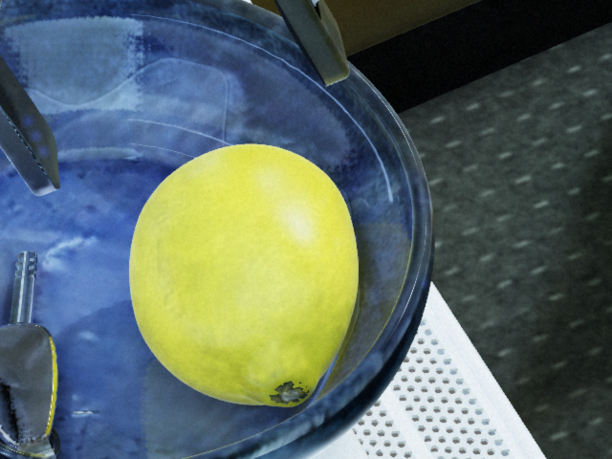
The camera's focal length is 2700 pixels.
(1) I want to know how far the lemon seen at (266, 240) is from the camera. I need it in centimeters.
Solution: Seen from the camera, the lemon seen at (266, 240) lies at a depth of 71.9 centimeters.
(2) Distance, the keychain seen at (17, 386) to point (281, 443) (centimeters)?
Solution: The distance from the keychain seen at (17, 386) to point (281, 443) is 9.8 centimeters.
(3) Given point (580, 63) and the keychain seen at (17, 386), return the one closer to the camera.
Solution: Depth-wise, of point (580, 63) and the keychain seen at (17, 386), the nearer is the keychain seen at (17, 386).
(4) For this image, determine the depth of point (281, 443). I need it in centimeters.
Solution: The distance from the camera to point (281, 443) comes out to 69.0 centimeters.
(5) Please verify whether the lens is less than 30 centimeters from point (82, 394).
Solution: no
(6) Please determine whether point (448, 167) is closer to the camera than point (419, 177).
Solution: no
